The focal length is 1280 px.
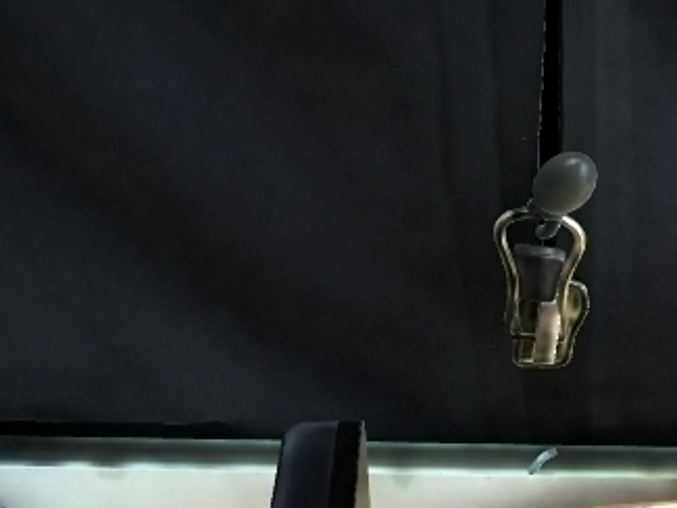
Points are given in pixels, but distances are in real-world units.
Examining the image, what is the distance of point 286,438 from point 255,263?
7.4cm

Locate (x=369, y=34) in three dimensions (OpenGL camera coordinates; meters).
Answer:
(0.004, 0.026, -0.149)

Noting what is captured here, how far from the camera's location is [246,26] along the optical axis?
0.508 ft

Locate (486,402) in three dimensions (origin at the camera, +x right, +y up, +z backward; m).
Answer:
(0.021, -0.021, -0.179)

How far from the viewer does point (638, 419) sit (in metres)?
0.175

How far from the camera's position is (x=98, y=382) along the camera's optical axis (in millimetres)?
182

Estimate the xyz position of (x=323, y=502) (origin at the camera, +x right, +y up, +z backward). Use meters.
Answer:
(-0.001, -0.018, -0.093)

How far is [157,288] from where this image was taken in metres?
0.180

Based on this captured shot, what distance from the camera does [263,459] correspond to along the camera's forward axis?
0.598ft

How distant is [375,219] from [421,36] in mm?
28

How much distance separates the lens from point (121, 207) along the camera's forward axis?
0.569ft

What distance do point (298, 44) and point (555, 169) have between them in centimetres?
4.2

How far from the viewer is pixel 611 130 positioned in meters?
0.152

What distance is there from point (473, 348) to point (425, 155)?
0.031 m

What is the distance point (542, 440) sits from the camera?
0.181 meters

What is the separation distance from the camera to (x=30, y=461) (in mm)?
186
